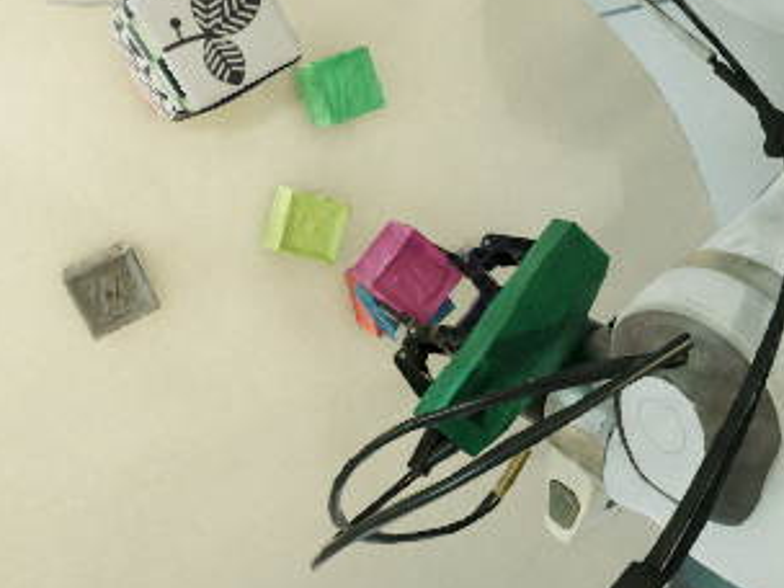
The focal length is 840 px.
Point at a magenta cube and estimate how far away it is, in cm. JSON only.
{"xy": [411, 259], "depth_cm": 61.0}
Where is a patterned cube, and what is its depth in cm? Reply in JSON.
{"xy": [176, 16], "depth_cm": 47.9}
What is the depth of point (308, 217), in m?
0.706
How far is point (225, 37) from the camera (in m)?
0.490
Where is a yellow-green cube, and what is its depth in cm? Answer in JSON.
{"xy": [287, 235], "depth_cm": 69.9}
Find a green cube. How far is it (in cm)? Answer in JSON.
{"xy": [344, 99], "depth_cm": 71.2}
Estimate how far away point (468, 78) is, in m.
0.816
